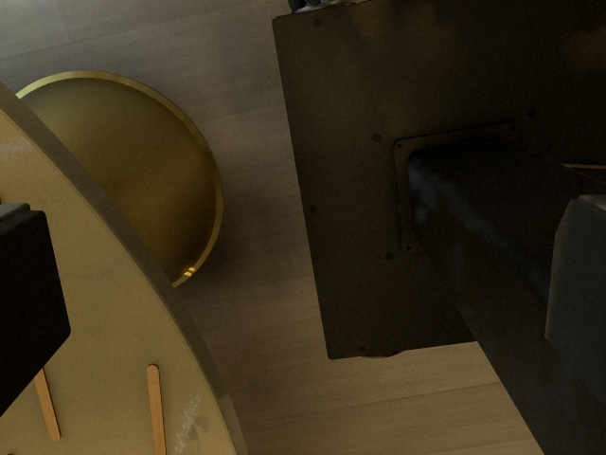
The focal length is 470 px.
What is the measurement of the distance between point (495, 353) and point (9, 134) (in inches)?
14.72

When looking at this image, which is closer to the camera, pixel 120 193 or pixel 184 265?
pixel 120 193

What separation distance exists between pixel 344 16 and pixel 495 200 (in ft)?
1.124

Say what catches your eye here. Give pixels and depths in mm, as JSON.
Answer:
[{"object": "wooden stick", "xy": [50, 411], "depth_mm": 238}]

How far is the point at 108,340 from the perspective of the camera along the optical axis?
8.88 inches

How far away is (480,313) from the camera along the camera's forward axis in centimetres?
42.0

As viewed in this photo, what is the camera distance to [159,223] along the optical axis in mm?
769

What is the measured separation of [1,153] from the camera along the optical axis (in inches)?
7.67

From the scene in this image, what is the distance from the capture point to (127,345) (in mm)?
226

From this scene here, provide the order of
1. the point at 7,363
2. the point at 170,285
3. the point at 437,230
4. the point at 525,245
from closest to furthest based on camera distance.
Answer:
the point at 7,363 < the point at 170,285 < the point at 525,245 < the point at 437,230

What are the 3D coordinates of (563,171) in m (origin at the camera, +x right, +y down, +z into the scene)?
(0.263, -0.057, 0.474)

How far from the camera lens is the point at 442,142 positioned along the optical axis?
0.665 meters

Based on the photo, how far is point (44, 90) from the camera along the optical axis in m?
0.845

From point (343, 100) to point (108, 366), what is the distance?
517 mm

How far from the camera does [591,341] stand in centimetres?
6.6

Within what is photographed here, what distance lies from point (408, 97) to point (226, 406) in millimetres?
527

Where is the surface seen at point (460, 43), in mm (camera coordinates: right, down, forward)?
(212, -248, 631)

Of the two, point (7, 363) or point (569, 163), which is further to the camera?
point (569, 163)
